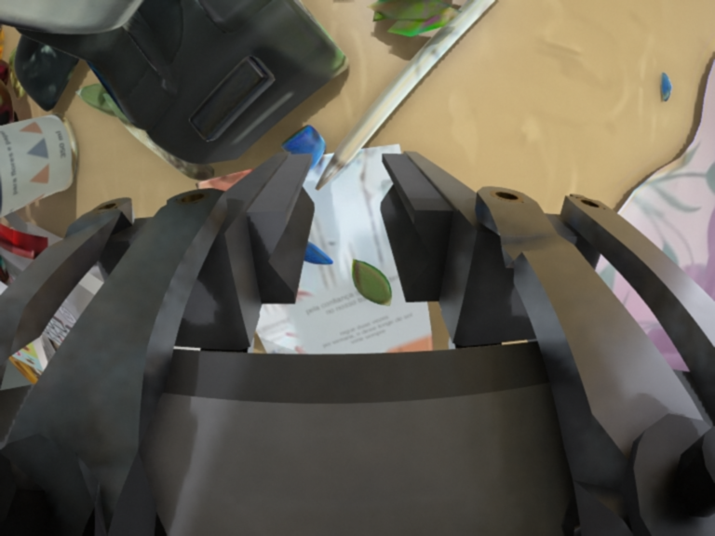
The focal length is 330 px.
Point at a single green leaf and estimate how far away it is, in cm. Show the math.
Location: (364, 283)
Edges: (352, 273), (391, 293)
Span in the image = √((391 - 352)² + (293 - 273)²) = 44 px
Actual span ≈ 2.3 cm
Distance from the camera = focal length · actual span / span in the image = 330 · 2.3 / 44 = 17.2 cm
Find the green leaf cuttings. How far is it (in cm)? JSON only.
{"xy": [420, 19], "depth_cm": 9.8}
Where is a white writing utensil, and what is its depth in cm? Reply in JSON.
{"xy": [476, 6], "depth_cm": 9.9}
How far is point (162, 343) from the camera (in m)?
0.02
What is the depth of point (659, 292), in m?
0.03
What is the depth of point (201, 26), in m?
0.09
